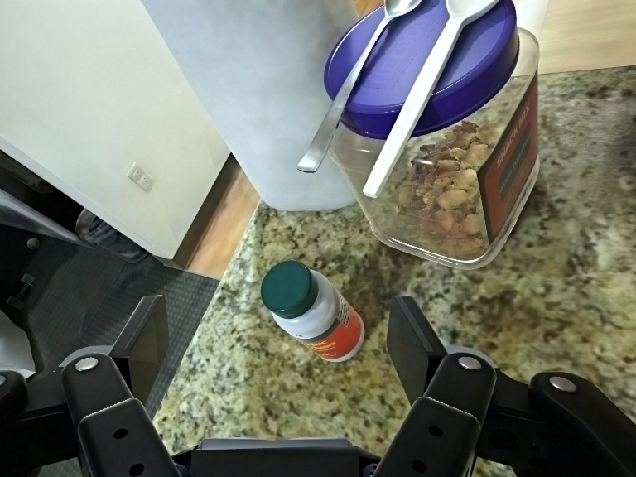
Q1. Find the distance between the spot at x=580, y=177 and the supplement bottle located at x=337, y=326. (Unit: mm) Answer in JSON.
A1. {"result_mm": 233}

Q2. How far is it from the spot at x=505, y=273 over to the metal spoon located at x=323, y=143? (Unit: mm) Answer in JSON.
A2. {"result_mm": 191}

Q3. Is the distance from the camera to the supplement bottle located at x=337, y=326 greater than the distance to the metal spoon located at x=323, y=143? Answer in JSON.
A3. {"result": true}

Q4. distance the spot at x=615, y=287 and the spot at x=354, y=251
(Unit: mm) Answer in JSON.
A4. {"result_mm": 197}

Q5. Tell me the depth offset from the spot at x=615, y=287 to the spot at x=580, y=177. (Unit: mm) Answer in JSON.
A5. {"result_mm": 51}

Q6. What is the distance between the camera and the spot at x=383, y=83? (Unit: mm) Answer in JSON.
A6. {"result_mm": 247}

Q7. Which of the spot at x=505, y=273 and the spot at x=354, y=251 is the camera farther from? Answer in JSON.
A7. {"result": "spot at x=354, y=251"}

